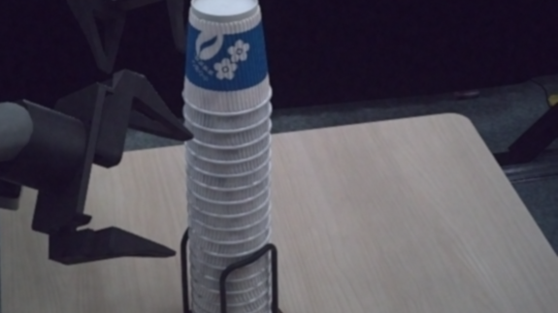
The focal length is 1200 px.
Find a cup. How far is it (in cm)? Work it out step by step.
Position in the image: (239, 126)
Opposite edges: (185, 118), (269, 116)
Size in the image = √((269 − 185)² + (118 − 116)²) = 84 px
Real size ≈ 7.4 cm
Depth = focal length × real size ÷ size in the image = 1200 × 7.4 ÷ 84 = 105.7 cm
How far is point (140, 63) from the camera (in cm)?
255.3
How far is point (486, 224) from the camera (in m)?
1.355
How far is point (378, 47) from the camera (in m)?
2.623
